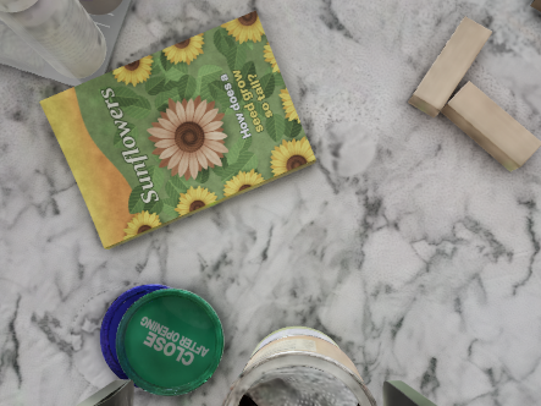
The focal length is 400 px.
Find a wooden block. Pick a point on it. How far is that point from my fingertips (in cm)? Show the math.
Where the fingertips would meet: pixel (259, 400), depth ≈ 15.0 cm
Wooden block: pixel (479, 109), depth ≈ 31.4 cm
Forward = object depth - fingertip depth = 31.4 - 15.0 = 16.4 cm
Right of the fingertips ≈ 17.2 cm
Down from the fingertips ≈ -17.1 cm
Distance = sqrt(forward^2 + right^2 + down^2) = sqrt(16.4^2 + 17.2^2 + (-17.1)^2) = 29.3 cm
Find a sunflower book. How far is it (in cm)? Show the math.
Pixel: (167, 113)
Edges: (73, 176), (285, 86)
Apparent span = sqrt((285 - 73)^2 + (176 - 86)^2) = 230 px
Real span ≈ 19.0 cm
Distance from the camera = focal length * real span / apparent span = 400 * 19.0 / 230 = 33.0 cm
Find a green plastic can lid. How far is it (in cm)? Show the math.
Pixel: (158, 349)
Edges: (116, 342), (224, 342)
Apparent span = 224 - 116 = 108 px
Real span ≈ 8.7 cm
Distance from the camera = focal length * real span / apparent span = 400 * 8.7 / 108 = 32.2 cm
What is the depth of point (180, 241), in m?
0.341
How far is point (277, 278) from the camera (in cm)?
33.4
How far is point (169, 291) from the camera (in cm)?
32.4
